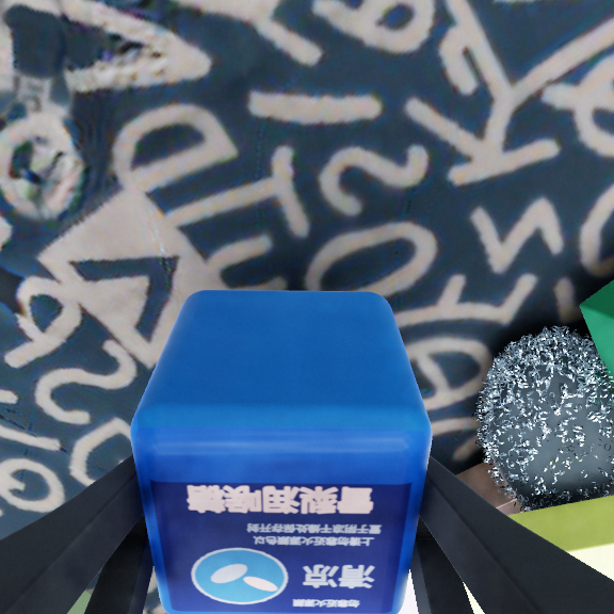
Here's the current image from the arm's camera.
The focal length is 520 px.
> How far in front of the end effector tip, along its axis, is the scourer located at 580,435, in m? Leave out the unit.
0.042
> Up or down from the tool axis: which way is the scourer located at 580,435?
down
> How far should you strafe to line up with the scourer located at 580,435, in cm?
right: 9.3
